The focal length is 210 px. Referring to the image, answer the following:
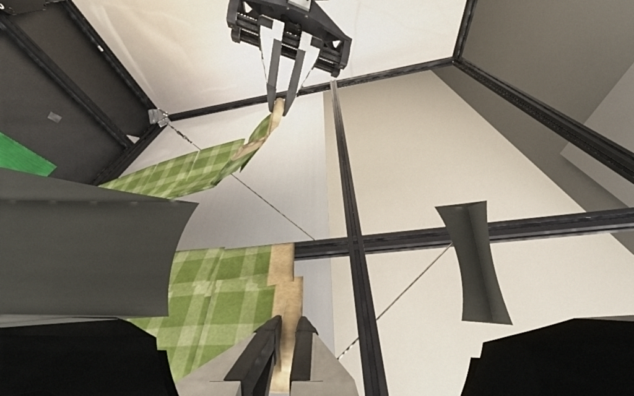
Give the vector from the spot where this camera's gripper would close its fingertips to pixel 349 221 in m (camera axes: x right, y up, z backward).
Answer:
(0.066, 0.057, -0.140)

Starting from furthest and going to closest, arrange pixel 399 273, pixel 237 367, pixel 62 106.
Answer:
pixel 399 273, pixel 62 106, pixel 237 367

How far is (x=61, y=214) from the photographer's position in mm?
15

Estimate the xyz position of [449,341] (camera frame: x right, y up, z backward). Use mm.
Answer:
(653, -708, -1021)

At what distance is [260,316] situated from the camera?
17.5 centimetres

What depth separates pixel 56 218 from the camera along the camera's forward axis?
0.015m

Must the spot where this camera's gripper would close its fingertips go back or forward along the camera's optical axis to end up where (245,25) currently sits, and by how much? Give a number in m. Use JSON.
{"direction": "forward", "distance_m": 0.087}

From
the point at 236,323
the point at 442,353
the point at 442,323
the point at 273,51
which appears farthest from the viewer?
the point at 442,323

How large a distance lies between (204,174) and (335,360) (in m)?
0.313

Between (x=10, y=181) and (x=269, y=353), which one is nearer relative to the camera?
(x=10, y=181)

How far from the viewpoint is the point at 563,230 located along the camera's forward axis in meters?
0.236

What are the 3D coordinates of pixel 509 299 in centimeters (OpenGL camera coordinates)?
(100.5, -53.2, -108.4)

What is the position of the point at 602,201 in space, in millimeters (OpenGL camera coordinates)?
(1664, -20, -1208)

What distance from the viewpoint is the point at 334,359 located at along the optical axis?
0.306 ft

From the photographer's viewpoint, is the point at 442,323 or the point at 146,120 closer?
the point at 146,120

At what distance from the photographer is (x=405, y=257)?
1337mm

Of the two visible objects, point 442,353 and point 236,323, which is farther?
point 442,353

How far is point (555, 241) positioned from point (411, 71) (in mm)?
1408

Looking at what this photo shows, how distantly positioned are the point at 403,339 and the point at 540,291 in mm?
758

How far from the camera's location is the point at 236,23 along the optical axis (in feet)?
0.790

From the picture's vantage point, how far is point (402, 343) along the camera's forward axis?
1.053 m

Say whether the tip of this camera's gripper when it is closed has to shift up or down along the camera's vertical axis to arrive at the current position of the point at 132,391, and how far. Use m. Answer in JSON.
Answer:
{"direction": "up", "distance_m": 0.080}

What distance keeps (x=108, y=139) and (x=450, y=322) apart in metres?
1.591

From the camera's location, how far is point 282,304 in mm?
169

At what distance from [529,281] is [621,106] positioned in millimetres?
1004

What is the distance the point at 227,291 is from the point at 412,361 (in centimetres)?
119.9

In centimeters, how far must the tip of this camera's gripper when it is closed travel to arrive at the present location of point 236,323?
5.6
